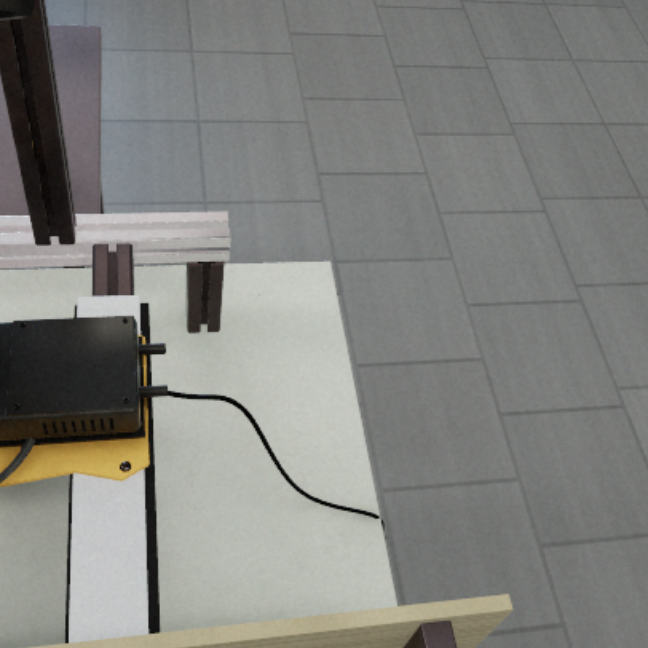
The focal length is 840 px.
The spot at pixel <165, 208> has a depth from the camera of 2.11 metres.
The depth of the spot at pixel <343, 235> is 2.14 metres.
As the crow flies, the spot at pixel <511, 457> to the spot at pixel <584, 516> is 0.19 metres.
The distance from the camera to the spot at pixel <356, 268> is 2.08 metres.
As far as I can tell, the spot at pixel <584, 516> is 1.77 metres from the camera.
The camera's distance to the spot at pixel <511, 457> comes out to 1.83 metres.
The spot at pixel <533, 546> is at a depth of 1.71 metres.
